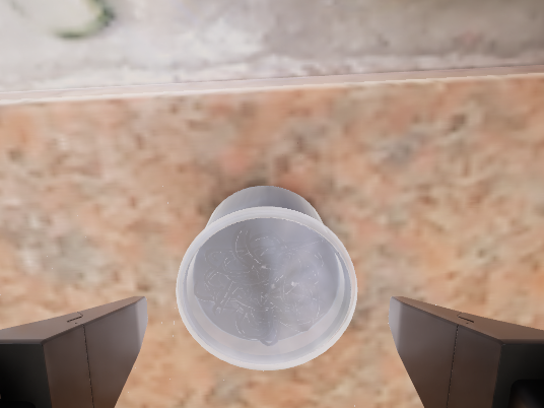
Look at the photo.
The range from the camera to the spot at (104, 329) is 153 millimeters.
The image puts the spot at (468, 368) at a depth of 137 millimeters.
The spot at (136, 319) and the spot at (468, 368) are 101 millimeters apart.
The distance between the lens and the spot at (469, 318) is 150 millimeters.
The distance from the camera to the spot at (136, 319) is 179 millimeters.
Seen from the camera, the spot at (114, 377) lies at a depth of 162 millimeters.
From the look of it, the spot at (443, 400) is 152 millimeters from the camera.
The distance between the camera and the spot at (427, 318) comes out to 159 millimeters.
